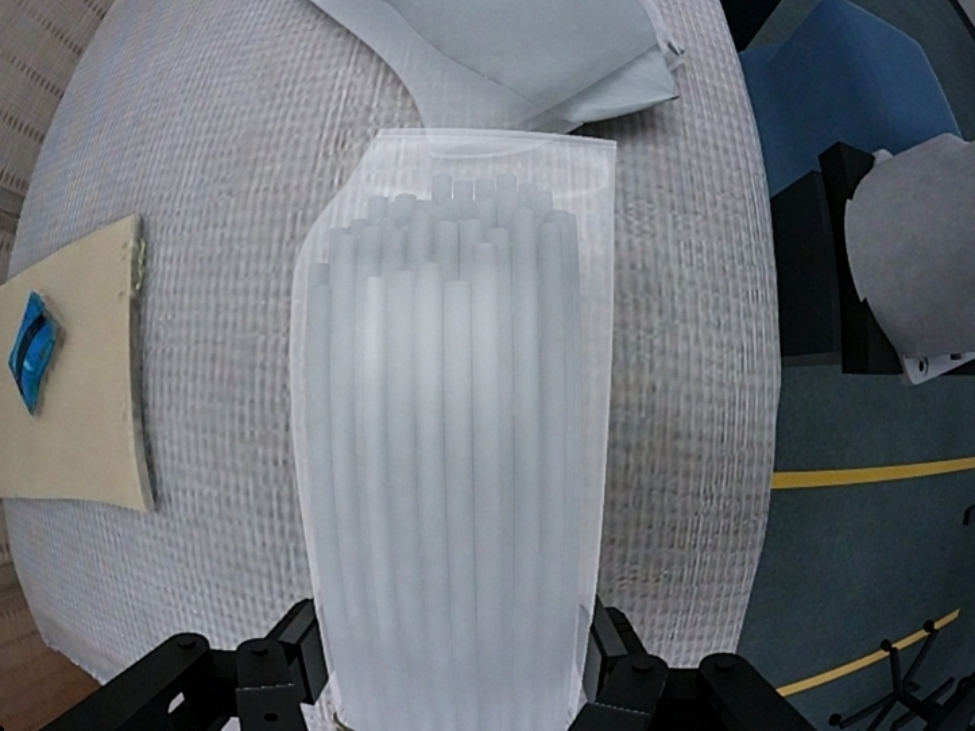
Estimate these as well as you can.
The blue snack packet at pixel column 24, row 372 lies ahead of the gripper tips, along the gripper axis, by 7.9 cm.
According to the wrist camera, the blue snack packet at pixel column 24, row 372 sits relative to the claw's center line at 7.0 cm up.
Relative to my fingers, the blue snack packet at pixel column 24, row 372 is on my left.
